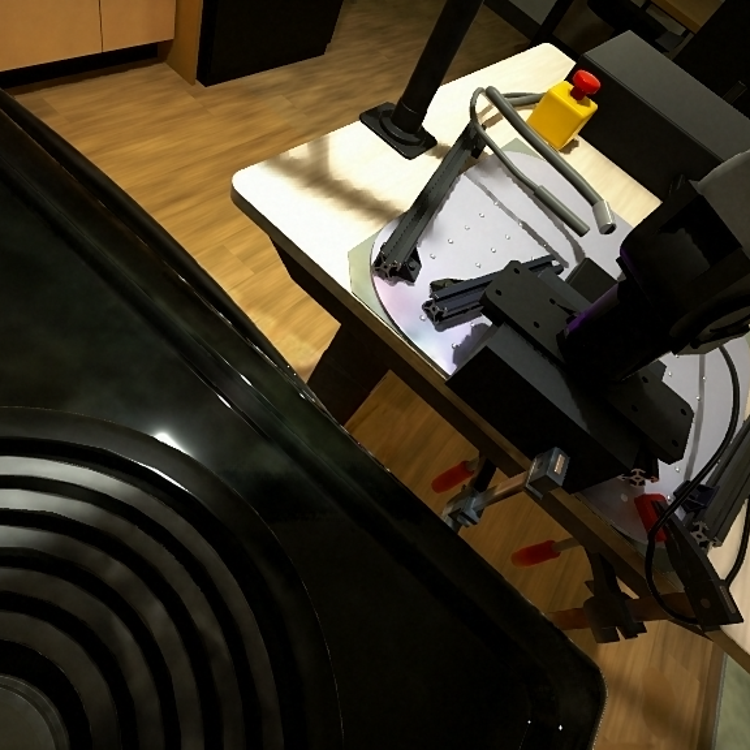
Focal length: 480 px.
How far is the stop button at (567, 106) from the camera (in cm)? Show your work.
Real span ≈ 7.2 cm
Edge pixels: (548, 91), (586, 122)
Span in the image = sqrt((586 - 548)^2 + (122 - 91)^2) = 49 px
Depth = focal length * real span / span in the image = 480 * 7.2 / 49 = 70.5 cm
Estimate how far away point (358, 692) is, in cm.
17.5
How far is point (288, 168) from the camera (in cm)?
50.4
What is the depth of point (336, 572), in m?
0.193
